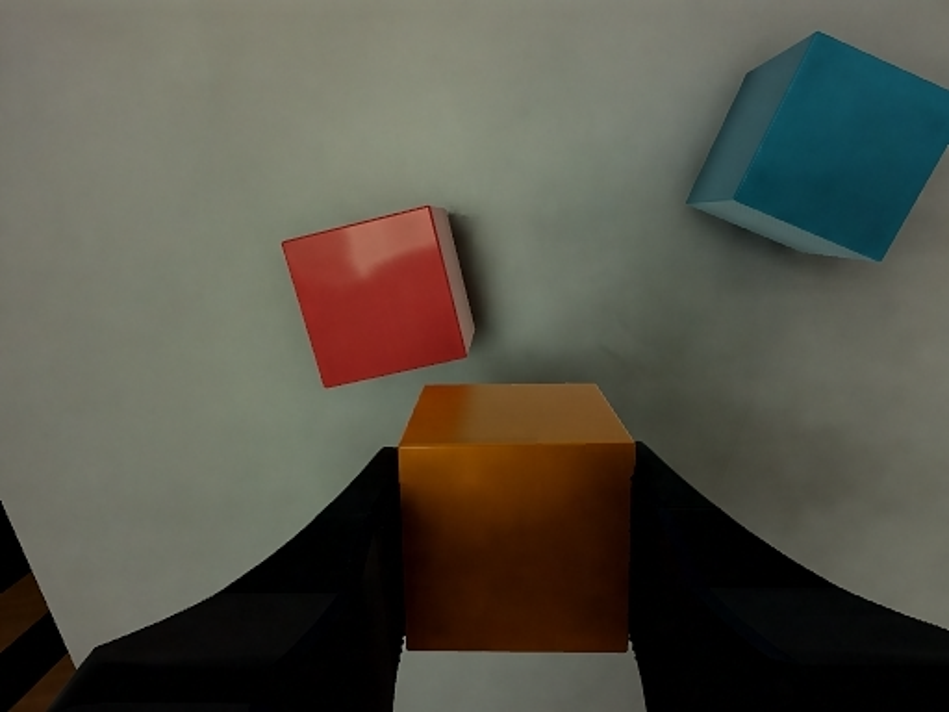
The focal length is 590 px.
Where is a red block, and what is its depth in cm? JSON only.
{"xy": [414, 295], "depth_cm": 15.2}
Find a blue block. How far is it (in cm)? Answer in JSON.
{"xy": [807, 123], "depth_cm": 13.8}
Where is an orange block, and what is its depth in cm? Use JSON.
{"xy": [503, 505], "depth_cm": 10.0}
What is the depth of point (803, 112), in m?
0.137
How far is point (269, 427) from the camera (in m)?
0.206
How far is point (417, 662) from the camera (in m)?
0.225
